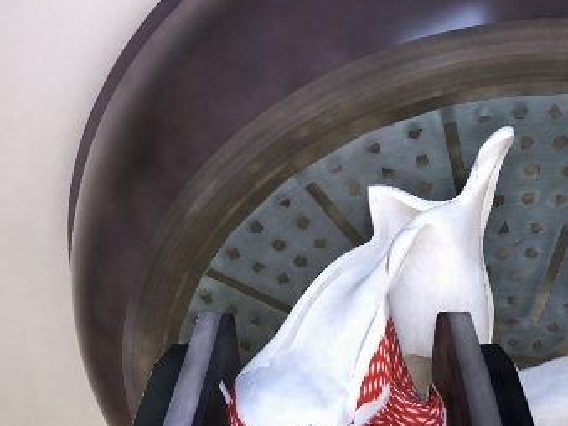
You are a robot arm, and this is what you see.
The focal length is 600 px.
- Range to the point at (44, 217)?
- 10 inches.
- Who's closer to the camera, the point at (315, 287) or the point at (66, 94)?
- The point at (315, 287).
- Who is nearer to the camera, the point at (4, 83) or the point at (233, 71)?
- The point at (233, 71).
